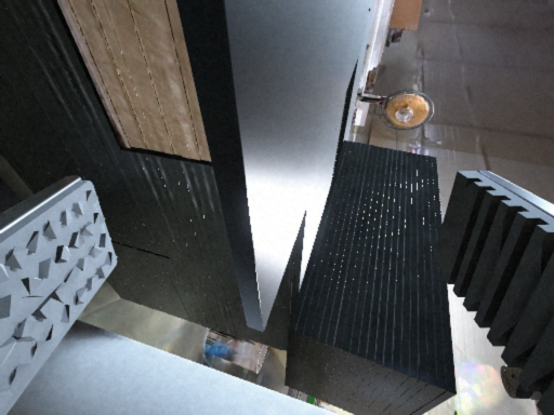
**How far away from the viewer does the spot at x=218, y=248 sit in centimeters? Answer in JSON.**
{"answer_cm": 60.2}

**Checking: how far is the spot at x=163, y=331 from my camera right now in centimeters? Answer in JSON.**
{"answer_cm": 137.5}

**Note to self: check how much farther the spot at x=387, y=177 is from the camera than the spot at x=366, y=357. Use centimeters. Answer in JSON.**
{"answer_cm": 34.9}

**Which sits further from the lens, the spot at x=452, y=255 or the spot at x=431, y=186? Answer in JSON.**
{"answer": "spot at x=431, y=186"}

